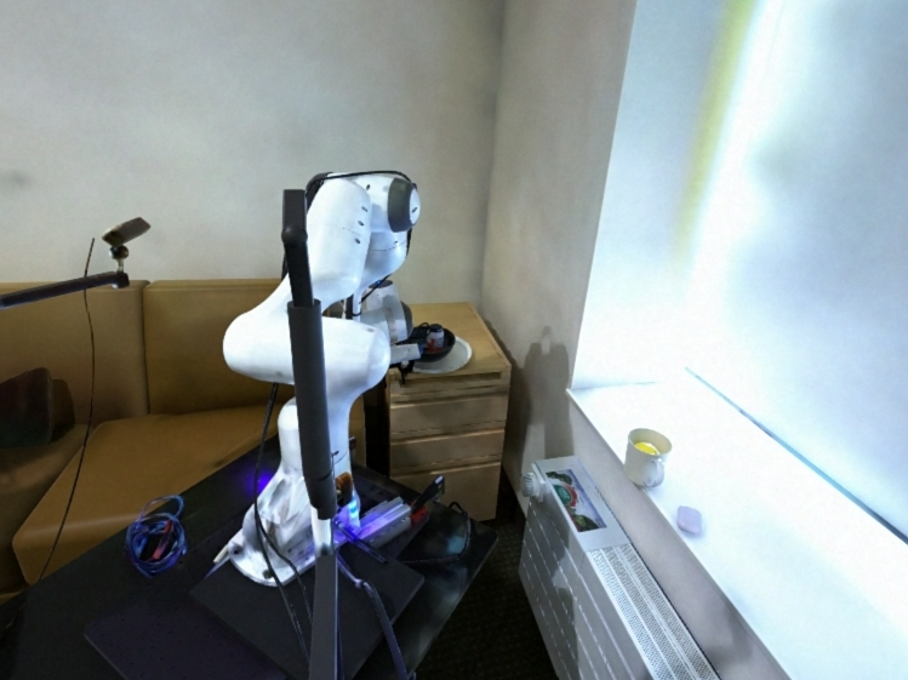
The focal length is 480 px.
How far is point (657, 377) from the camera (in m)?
1.452
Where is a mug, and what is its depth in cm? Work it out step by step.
Pixel: (638, 470)
Endpoints: (643, 487), (652, 429)
Size in pixels = sqrt((652 - 643)**2 + (487 - 429)**2) = 59 px
Real size ~ 12.4 cm
Distance = focal length * real size / size in pixels = 480 * 12.4 / 59 = 100.9 cm
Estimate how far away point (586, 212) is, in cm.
126.1
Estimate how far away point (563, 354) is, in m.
1.419
